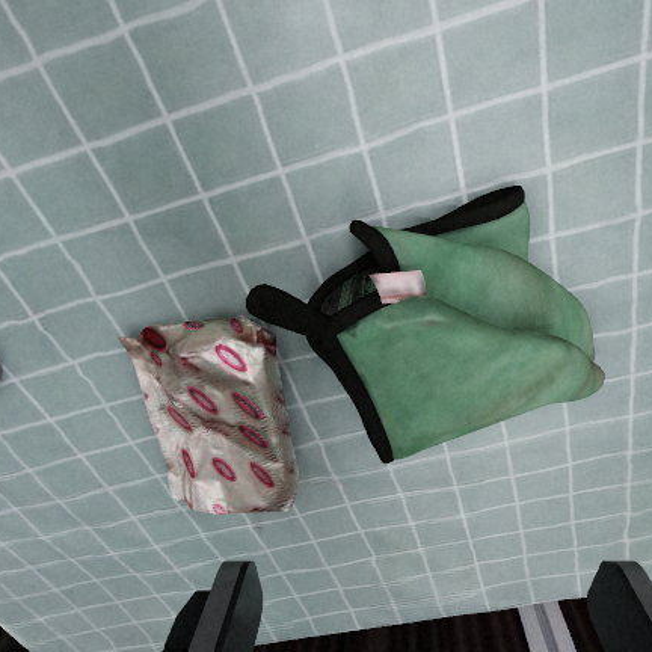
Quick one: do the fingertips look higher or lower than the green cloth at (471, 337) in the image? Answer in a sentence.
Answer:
In the image, the fingertips appear lower than the green cloth at (471, 337).
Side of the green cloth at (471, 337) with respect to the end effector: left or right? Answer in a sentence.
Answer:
The lateral correction needed for the green cloth at (471, 337) is to the right.
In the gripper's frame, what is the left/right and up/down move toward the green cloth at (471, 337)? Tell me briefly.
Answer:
Shift 2.9 cm right and 1.9 cm up.
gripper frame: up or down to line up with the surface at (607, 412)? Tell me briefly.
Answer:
It's down in the gripper's frame.
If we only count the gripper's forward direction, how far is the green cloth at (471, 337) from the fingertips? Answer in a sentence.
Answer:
Along the tool axis, the green cloth at (471, 337) sits beyond the tool tip by 8.6 cm.
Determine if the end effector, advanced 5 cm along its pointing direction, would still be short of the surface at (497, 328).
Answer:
Yes
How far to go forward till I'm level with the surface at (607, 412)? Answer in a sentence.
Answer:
The approach depth from the fingertips to the surface at (607, 412) is about 16.4 cm.
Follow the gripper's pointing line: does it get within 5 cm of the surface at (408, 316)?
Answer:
Yes
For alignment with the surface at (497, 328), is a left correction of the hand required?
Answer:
No
